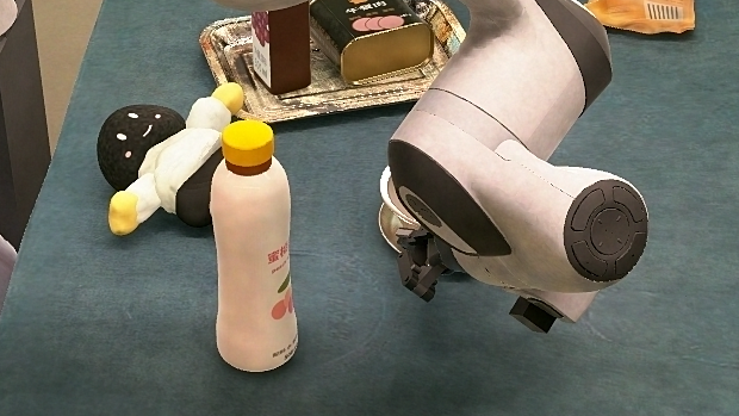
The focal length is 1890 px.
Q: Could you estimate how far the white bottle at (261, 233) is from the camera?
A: 141 centimeters or so.
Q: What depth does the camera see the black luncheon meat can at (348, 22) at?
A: Roughly 182 centimeters from the viewpoint.
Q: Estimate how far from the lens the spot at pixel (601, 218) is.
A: The depth is 124 centimeters.
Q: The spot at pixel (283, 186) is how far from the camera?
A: 141 centimeters from the camera.
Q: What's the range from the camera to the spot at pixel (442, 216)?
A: 126 centimeters, roughly.
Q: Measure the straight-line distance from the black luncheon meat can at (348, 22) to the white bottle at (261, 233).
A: Roughly 46 centimeters.
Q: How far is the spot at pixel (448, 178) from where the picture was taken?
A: The depth is 125 centimeters.
